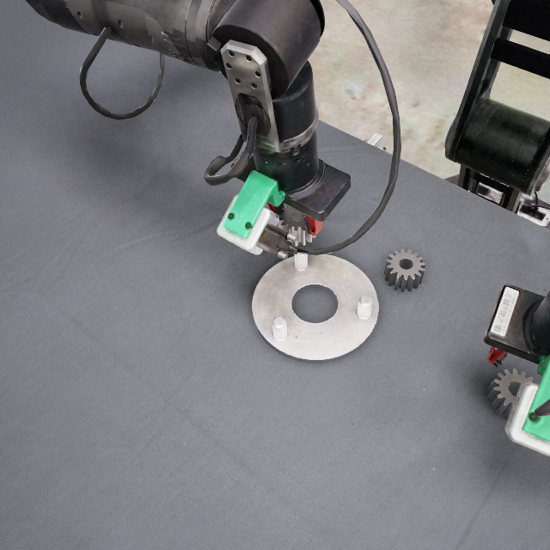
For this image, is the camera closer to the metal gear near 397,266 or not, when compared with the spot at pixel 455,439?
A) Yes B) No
B
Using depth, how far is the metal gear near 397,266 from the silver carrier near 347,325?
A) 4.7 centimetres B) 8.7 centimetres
B
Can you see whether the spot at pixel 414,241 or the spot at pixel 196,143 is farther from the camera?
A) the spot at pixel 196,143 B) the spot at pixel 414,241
A
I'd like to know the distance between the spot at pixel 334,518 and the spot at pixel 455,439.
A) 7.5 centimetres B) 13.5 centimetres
B
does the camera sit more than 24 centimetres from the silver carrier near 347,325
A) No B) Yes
B
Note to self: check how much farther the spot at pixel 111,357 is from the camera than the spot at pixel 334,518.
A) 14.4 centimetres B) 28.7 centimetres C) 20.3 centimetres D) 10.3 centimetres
D
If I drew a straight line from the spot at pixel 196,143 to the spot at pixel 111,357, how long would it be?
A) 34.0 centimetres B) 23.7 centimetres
A
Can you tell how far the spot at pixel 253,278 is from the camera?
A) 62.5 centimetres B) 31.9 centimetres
A
